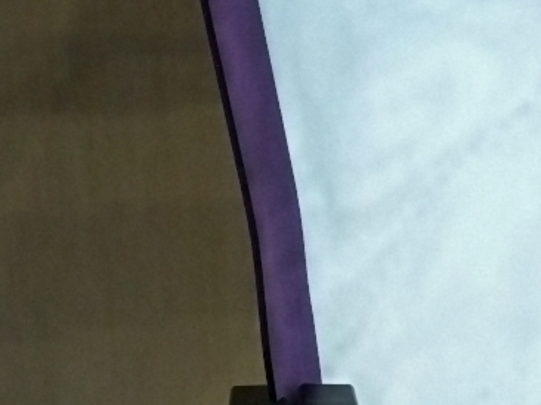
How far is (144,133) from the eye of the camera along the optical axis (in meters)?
0.281

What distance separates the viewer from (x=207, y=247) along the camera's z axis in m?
0.291

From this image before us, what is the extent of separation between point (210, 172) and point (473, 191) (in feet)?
0.362

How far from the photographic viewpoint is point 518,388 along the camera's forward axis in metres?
0.216

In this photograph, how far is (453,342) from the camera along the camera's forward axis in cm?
18.6

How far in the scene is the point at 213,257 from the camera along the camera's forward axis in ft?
0.956

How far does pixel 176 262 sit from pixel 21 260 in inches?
1.65

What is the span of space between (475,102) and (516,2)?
0.097 ft

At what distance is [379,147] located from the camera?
160 mm

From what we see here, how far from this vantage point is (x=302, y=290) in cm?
13.5

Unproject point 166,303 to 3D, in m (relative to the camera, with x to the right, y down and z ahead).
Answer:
(-0.029, 0.028, 0.290)

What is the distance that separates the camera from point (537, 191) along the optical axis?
217mm

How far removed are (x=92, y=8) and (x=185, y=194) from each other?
0.180 feet

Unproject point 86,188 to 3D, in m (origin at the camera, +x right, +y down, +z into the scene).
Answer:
(-0.049, -0.004, 0.280)

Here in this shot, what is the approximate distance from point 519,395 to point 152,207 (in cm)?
11.4

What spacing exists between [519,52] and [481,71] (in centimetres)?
1.8

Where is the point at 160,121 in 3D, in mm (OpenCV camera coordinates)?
(-29, -21, 281)

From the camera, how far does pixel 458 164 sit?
0.184 meters
